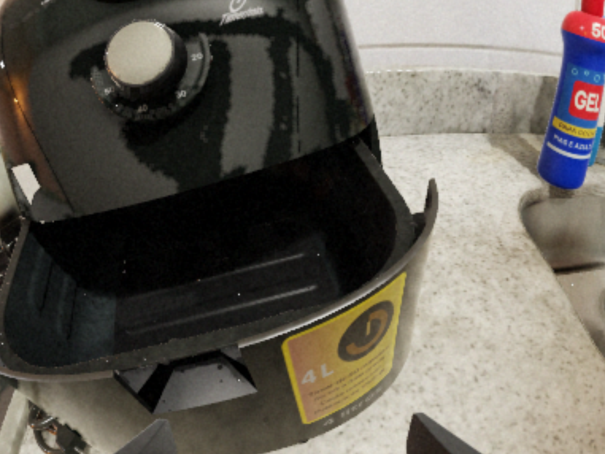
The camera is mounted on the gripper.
Input: please estimate depth for the spot at pixel (111,56)
Output: ~5.6 inches
Input: distance the blue bottle located at (559,167) and the black air fryer located at (256,46)
Output: ~15.1 inches
Input: State how much farther from the camera the blue bottle located at (559,167) is than the black air fryer located at (256,46).
Output: ~8.4 inches
Input: Looking at this photo, what's the depth of the spot at pixel (520,81)?
Output: ~18.5 inches
Input: Find which of the spot at pixel (272,264) and the spot at pixel (280,113) lies farther from the camera.
Output: the spot at pixel (272,264)
Input: need distance the spot at pixel (569,73) to the spot at pixel (280,113)
Output: ~13.6 inches
